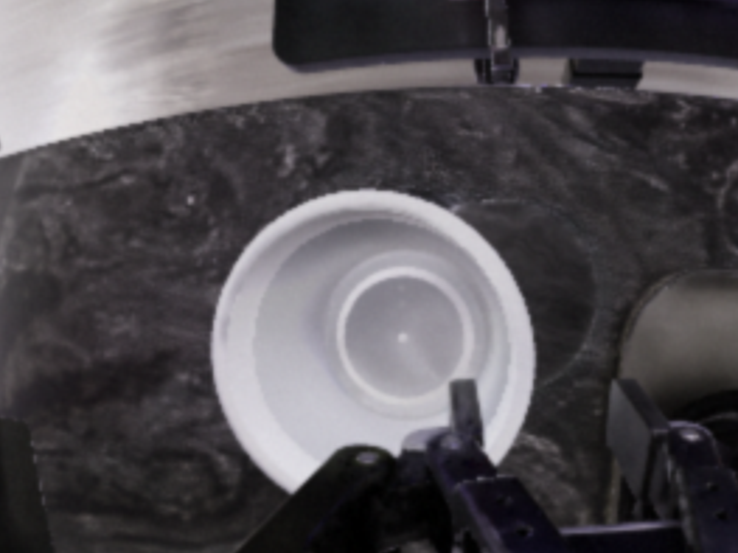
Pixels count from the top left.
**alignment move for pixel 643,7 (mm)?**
right: 119; up: 194

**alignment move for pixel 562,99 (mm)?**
right: 28; up: 102

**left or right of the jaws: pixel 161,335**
left

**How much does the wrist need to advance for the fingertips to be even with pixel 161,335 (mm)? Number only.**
123

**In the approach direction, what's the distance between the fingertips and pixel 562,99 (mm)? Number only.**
116

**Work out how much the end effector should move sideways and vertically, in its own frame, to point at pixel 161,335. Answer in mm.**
left: 182; down: 16

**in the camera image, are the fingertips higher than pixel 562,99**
No.

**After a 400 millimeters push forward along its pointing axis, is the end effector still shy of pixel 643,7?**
No.

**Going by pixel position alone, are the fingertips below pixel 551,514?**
No.

